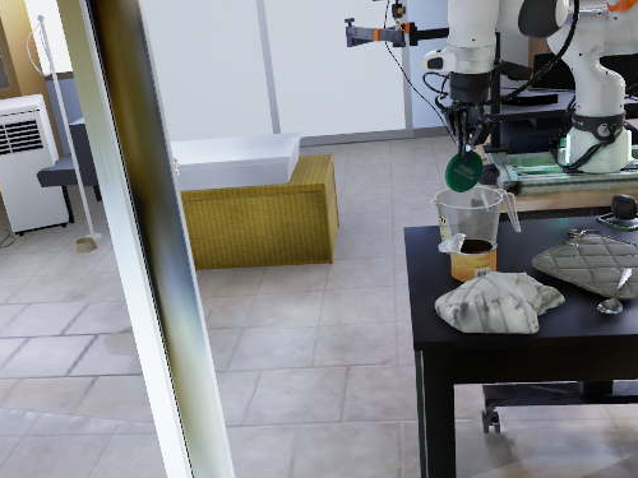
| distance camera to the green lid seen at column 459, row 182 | 131.1 centimetres |
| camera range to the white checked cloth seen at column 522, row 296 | 108.4 centimetres |
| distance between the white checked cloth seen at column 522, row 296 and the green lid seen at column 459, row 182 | 31.2 centimetres |
